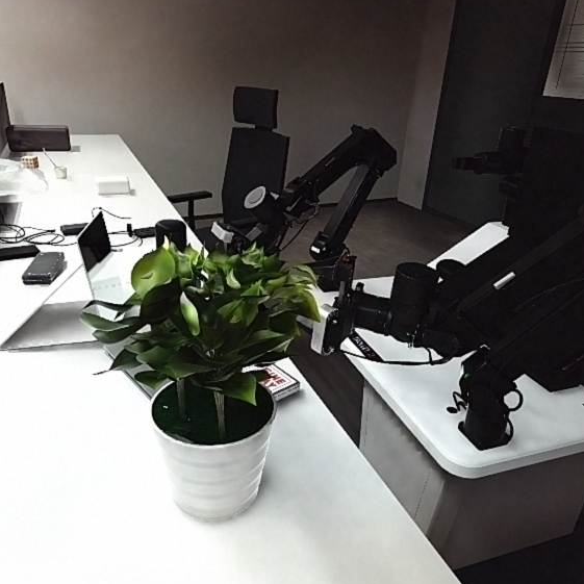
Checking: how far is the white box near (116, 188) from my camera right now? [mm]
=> roughly 2092 millimetres
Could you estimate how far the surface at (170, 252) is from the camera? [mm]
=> roughly 568 millimetres
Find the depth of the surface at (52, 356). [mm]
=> roughly 955 millimetres
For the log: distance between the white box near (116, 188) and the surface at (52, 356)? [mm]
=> roughly 1292 millimetres
